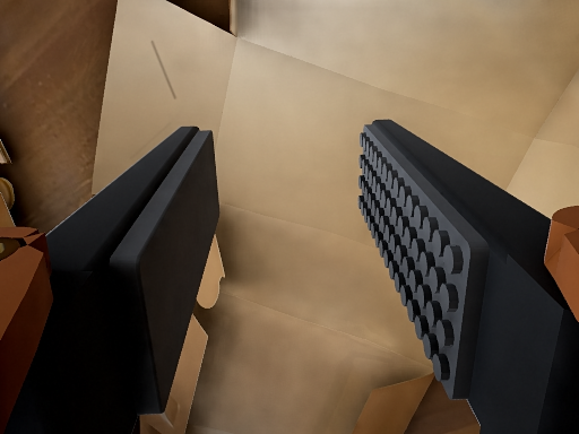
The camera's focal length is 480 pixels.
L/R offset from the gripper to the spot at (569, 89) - 9.7 cm to the right
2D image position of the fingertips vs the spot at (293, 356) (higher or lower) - higher
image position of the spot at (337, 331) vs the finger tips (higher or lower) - lower
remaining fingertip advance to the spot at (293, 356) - 8.2 cm
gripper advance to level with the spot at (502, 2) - 6.4 cm
